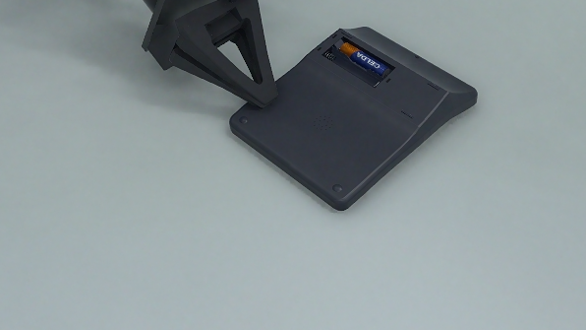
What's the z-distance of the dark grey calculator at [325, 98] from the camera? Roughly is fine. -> 0.61 m
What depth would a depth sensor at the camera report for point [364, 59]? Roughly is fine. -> 0.62 m
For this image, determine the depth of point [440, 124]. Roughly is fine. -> 0.59 m
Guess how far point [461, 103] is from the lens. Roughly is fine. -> 0.60 m
